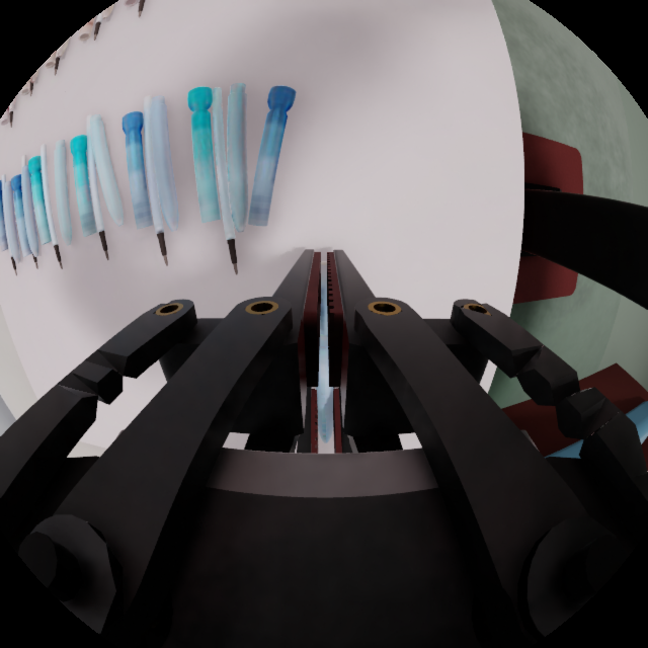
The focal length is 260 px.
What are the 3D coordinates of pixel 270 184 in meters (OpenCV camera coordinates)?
(-0.026, -0.068, 0.115)

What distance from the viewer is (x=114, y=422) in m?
0.210

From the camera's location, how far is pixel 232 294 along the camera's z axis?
0.150 metres

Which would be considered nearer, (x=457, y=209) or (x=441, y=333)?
(x=441, y=333)

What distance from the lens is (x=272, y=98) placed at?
0.092 m

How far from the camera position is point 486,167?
11.5 centimetres

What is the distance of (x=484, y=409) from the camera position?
0.023 meters

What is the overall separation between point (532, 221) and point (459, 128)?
54.1 centimetres

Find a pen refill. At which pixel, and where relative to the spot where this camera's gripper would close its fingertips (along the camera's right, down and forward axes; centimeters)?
[217,110], offset (-5.6, -8.8, -2.4)

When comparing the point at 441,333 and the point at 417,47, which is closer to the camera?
the point at 441,333

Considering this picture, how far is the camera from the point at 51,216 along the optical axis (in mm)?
113

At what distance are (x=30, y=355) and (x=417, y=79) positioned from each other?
1.472 feet

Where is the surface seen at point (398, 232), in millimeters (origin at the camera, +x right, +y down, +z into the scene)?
(41, -50, 135)

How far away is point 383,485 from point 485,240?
16.2cm

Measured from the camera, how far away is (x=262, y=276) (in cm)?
14.6

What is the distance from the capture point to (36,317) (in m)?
0.153

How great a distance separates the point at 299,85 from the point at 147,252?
13.2 cm
